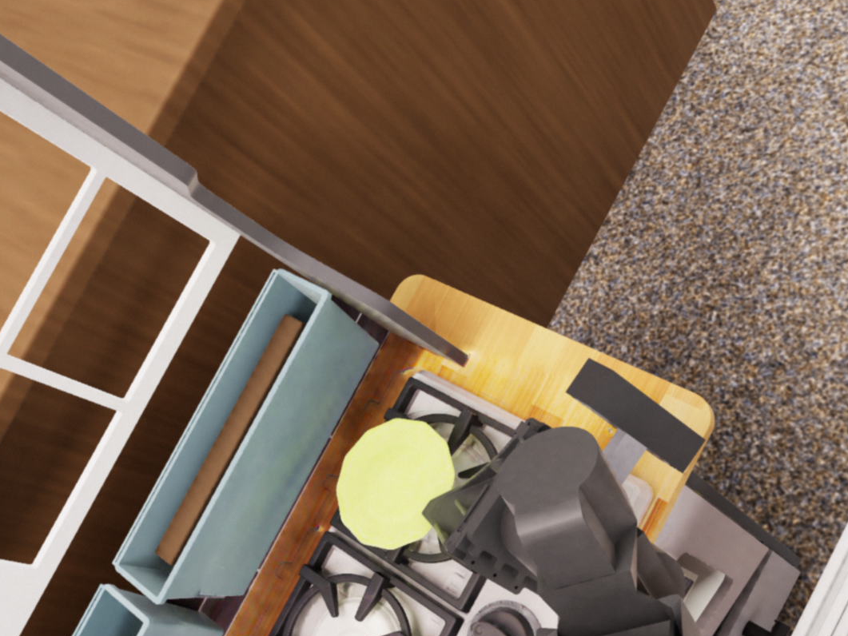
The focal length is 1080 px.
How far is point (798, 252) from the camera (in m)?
1.29
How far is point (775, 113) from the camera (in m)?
1.36
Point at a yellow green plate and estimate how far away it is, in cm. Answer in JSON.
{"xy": [372, 502], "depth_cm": 79.3}
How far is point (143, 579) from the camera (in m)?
0.76
